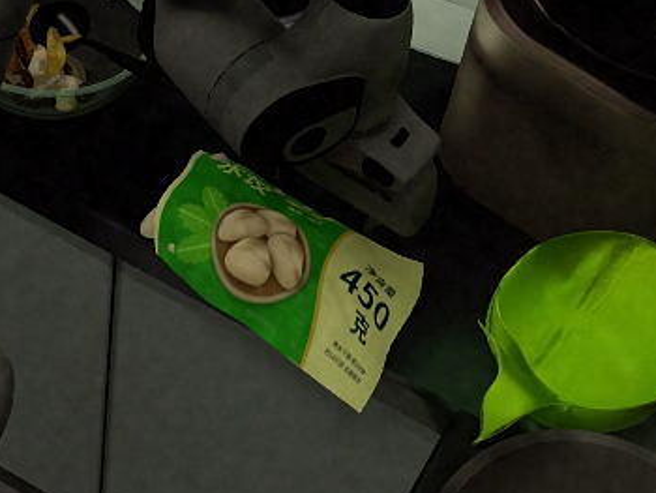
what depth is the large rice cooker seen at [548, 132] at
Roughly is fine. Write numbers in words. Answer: one hundred ten centimetres
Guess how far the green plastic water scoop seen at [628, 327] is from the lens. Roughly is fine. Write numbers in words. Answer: one hundred sixteen centimetres
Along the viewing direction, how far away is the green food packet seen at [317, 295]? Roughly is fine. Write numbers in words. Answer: one hundred ten centimetres
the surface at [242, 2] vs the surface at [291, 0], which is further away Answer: the surface at [291, 0]
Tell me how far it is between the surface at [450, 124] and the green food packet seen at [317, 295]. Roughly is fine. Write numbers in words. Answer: twenty-three centimetres
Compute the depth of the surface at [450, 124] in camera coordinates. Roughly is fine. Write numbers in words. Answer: one hundred twenty centimetres
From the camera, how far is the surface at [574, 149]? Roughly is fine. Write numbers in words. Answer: one hundred nine centimetres
